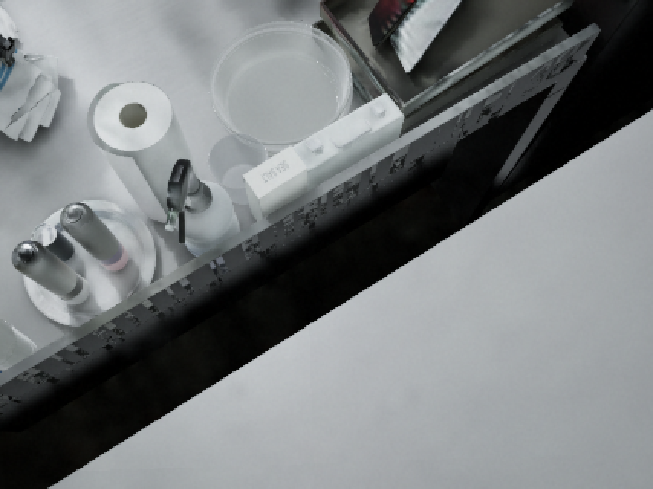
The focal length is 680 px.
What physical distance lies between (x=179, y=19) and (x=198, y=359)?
107.6cm

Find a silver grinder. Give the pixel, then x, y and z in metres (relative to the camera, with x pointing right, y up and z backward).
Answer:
(75,226), at (-0.365, 0.026, -0.987)

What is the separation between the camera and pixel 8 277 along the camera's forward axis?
1.18 meters

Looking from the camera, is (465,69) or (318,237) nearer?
(465,69)

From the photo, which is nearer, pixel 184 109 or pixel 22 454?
pixel 184 109

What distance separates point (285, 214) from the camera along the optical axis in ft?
3.69

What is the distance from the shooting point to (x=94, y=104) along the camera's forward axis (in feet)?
3.25

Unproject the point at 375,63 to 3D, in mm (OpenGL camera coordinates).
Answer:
(91, 337, -1273)

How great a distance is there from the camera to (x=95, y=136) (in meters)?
1.01

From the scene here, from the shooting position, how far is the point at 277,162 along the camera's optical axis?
3.526 ft

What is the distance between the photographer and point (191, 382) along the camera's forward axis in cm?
204.4

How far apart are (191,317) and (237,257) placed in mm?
774

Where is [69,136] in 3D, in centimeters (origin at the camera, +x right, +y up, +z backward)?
(-48.2, 20.2, -126.9)

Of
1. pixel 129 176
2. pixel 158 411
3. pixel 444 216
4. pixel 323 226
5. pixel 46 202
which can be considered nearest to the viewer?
pixel 129 176

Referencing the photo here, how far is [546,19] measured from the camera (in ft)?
4.20

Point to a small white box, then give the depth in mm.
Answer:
[283,173], 1069 mm

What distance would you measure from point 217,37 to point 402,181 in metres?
0.77

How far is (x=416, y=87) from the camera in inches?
49.62

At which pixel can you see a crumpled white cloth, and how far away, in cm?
[17,113], 123.5 cm

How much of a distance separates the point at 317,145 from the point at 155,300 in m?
0.36
